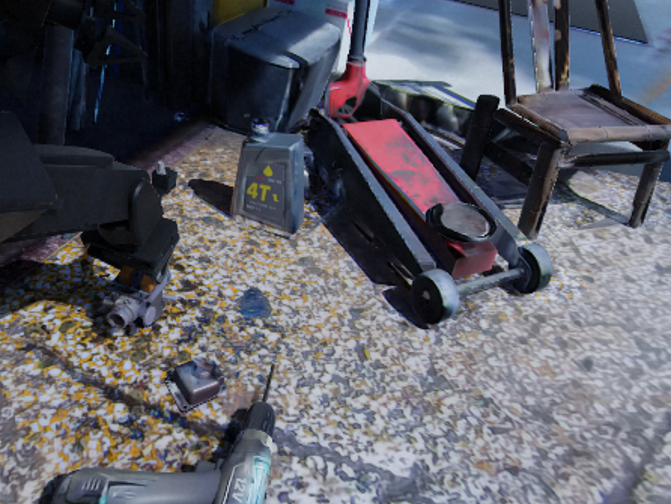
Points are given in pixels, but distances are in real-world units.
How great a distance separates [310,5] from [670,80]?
4.253 ft

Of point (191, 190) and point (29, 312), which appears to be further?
point (191, 190)

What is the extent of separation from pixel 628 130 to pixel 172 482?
99.5cm

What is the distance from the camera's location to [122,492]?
0.593 meters

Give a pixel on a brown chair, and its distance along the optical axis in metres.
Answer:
(570, 124), 1.122 metres

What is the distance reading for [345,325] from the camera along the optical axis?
0.899 metres

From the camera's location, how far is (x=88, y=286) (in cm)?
87.1

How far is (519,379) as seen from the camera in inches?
34.38

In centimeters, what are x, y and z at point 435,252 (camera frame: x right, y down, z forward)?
(16.9, -0.1, 98.9)

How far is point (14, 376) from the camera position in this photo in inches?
28.73

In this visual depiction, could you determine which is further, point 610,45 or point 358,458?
point 610,45

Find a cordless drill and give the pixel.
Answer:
[86, 500]

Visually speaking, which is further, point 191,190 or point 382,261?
point 191,190

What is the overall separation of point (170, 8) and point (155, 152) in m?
0.321

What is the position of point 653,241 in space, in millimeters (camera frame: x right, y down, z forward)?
(667, -24, 1239)

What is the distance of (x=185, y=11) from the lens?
1265 millimetres

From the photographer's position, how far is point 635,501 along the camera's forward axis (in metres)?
0.745

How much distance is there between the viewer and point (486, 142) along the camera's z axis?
1.242 meters

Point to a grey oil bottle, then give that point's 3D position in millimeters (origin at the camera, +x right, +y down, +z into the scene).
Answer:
(271, 194), at (-111, -100, 996)

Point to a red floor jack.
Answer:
(355, 133)

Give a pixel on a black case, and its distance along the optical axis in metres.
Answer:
(259, 60), 1.192 metres

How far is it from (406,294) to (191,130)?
0.656m
